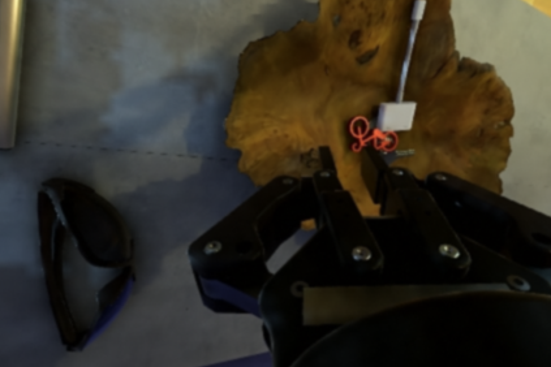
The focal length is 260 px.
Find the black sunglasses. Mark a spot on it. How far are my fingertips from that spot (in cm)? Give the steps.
Where the fingertips would meet: pixel (345, 159), depth: about 17.1 cm
Black sunglasses: pixel (106, 238), depth: about 18.0 cm
Ahead = object depth - fingertip depth = 18.0 - 17.1 = 0.9 cm
Right of the fingertips: about -16.4 cm
Down from the fingertips: about 5.4 cm
Total distance = sqrt(ahead^2 + right^2 + down^2) = sqrt(0.9^2 + (-16.4)^2 + 5.4^2) = 17.3 cm
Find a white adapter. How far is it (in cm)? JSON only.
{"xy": [403, 121], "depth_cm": 25.5}
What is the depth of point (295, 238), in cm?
27.4
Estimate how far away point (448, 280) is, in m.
0.074
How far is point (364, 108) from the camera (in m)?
0.250
